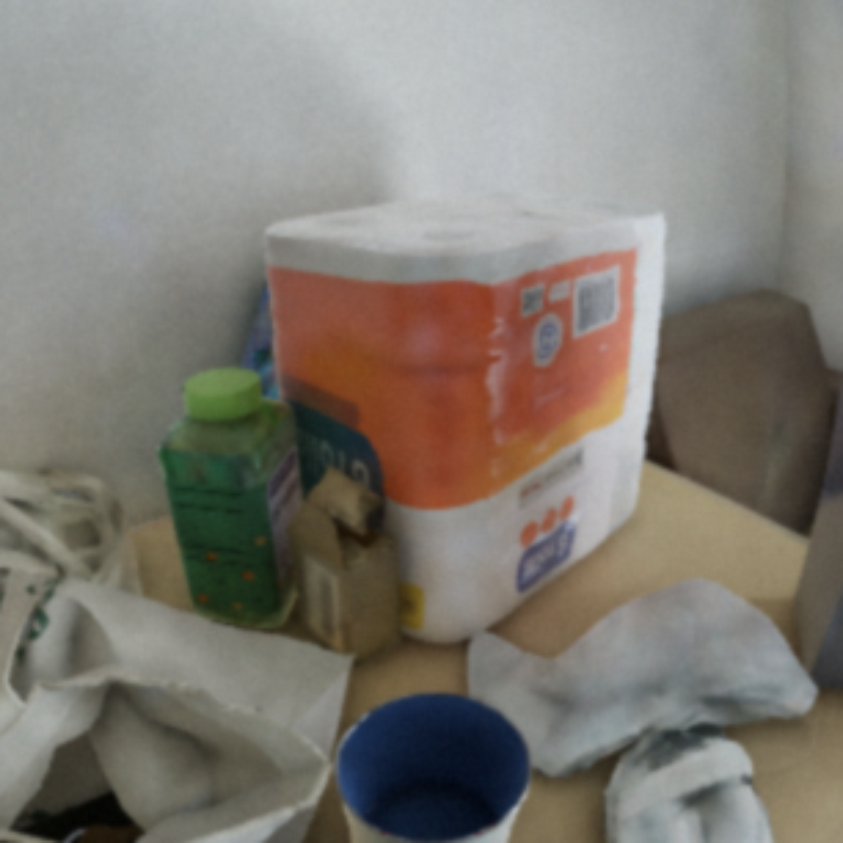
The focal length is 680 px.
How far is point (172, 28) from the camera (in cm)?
55.4
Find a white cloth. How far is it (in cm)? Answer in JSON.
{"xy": [703, 814], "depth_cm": 27.9}
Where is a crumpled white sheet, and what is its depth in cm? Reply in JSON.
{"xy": [668, 670], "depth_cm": 36.6}
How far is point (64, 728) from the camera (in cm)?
28.0
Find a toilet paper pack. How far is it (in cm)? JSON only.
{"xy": [378, 320], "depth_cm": 41.8}
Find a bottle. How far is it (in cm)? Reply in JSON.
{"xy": [230, 552], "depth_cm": 48.7}
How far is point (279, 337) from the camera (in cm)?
51.8
